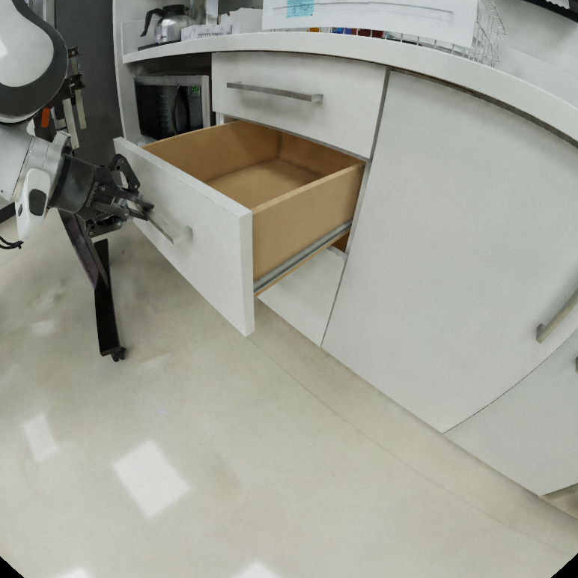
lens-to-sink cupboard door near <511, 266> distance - 34 centimeters.
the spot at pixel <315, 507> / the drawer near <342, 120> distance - 87 centimeters.
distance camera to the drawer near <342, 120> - 41 centimeters.
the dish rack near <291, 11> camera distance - 45 centimeters.
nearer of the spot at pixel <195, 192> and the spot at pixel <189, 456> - The spot at pixel <195, 192>.
